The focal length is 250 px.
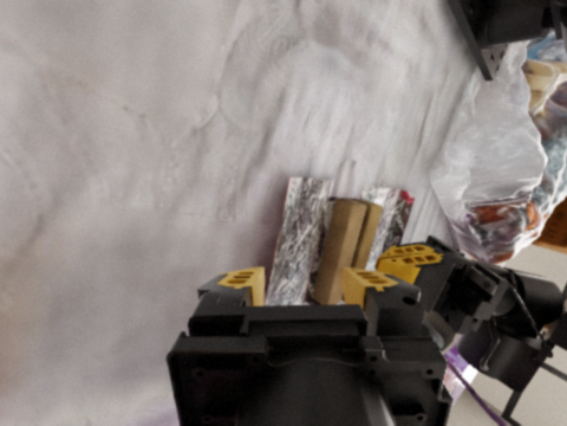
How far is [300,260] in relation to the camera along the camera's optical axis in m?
0.243

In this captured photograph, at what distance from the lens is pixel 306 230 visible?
0.235 meters

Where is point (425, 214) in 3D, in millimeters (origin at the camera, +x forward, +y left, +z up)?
(421, -249, -3)

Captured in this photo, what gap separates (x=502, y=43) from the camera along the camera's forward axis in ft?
0.964

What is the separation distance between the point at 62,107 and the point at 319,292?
0.828 ft

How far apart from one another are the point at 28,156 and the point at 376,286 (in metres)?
0.177

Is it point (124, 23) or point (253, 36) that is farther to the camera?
point (253, 36)

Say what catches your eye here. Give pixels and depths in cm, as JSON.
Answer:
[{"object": "brown wooden block", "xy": [332, 253], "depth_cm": 26.1}]

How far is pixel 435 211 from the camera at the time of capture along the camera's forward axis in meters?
0.442

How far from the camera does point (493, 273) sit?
0.754 feet

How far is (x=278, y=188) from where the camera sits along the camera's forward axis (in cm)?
21.5

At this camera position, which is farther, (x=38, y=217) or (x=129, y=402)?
(x=129, y=402)

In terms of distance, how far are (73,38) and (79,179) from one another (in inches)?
2.58

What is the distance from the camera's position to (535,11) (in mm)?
251

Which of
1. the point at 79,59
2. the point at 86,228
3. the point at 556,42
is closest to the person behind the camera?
the point at 79,59

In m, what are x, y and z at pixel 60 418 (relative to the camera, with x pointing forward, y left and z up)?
(0.167, 0.143, -0.132)

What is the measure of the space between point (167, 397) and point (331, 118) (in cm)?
27.8

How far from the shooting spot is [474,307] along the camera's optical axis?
22.9 centimetres
